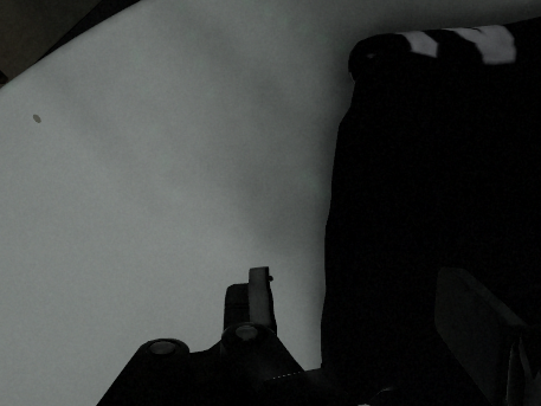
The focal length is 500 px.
Q: Can you tell if the spot at <244, 334> is closer to the camera than the spot at <101, 226>? True or false?
A: true
Q: What's the camera-distance offset of the spot at <412, 360> beyond the spot at <457, 46>? No need to be exact. Use a full sentence.
A: Seen from the camera, the spot at <412, 360> lies further off than the spot at <457, 46> by about 4 centimetres.
Q: how far away is the spot at <210, 24> from the camera in this shot
No need to be exact. Use a full sentence.
A: Looking through the camera, the spot at <210, 24> is about 19 centimetres away.
